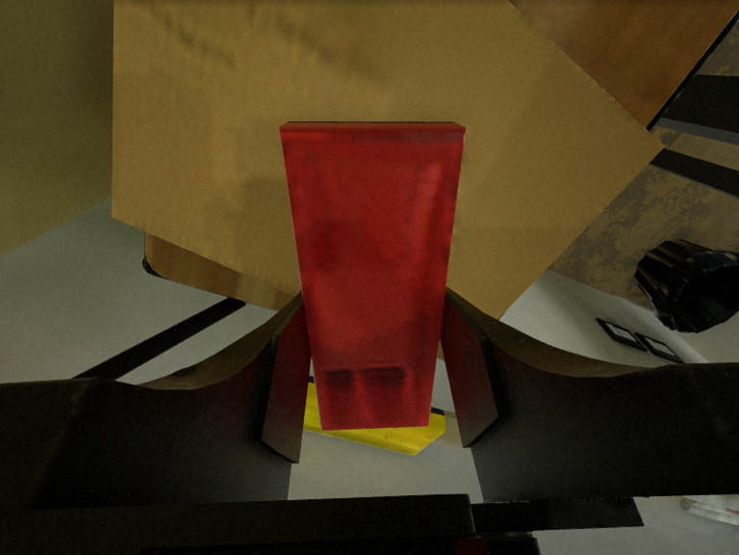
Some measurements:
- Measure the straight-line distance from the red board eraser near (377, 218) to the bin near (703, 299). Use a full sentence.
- The real-world distance between the red board eraser near (377, 218) and the bin near (703, 299) is approximately 1.436 metres.
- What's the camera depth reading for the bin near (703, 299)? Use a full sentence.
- The bin near (703, 299) lies at roughly 1.056 metres from the camera.
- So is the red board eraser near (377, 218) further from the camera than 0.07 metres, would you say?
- yes
